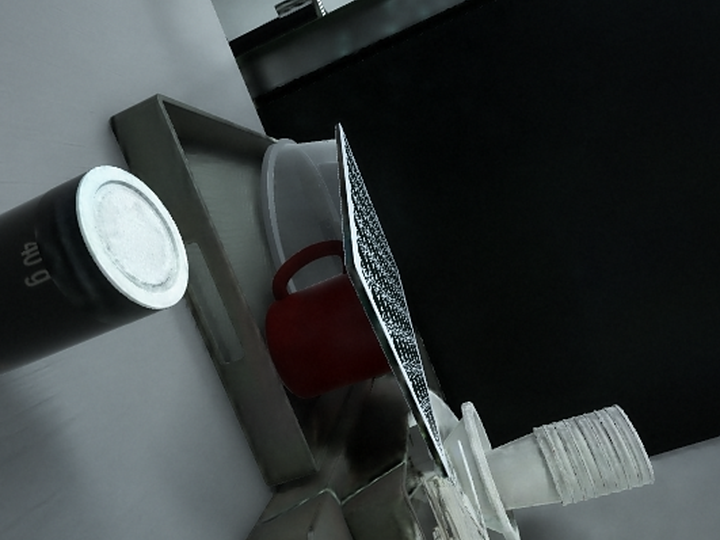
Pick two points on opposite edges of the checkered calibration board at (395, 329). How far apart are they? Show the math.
Real span ≈ 22.7 cm
Edge pixels: (339, 184), (447, 463)
Span in the image = √((447 - 339)² + (463 - 184)²) = 299 px
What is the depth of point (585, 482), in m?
0.504
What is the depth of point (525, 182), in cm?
65.8
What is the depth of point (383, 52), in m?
0.659
